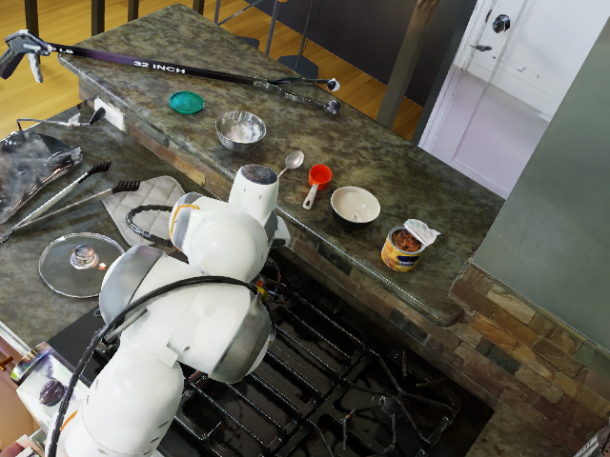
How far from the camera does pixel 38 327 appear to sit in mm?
1502

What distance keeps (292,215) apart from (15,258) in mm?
624

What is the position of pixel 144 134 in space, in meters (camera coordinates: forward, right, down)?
(1.932, -0.429, -0.251)

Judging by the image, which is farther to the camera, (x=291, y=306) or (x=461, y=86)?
(x=461, y=86)

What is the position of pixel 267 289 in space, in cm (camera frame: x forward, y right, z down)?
(134.4, -7.0, 11.4)

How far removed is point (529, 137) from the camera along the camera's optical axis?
10.043ft

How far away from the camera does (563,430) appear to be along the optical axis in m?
1.54

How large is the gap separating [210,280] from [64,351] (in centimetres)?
73.6

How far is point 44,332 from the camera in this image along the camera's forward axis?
4.911 ft

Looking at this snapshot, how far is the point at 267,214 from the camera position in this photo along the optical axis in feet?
4.17

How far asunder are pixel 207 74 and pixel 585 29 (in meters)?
1.56

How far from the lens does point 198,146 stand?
174.9 centimetres

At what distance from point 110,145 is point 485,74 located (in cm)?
173.5

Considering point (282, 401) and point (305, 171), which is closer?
point (282, 401)

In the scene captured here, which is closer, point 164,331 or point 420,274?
point 164,331

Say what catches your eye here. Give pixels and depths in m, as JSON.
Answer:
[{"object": "opened tin can", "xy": [396, 261], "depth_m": 1.564}, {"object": "stove grate", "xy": [193, 389], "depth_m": 1.423}]

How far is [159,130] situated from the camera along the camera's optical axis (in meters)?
1.79

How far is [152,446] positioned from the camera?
2.906 feet
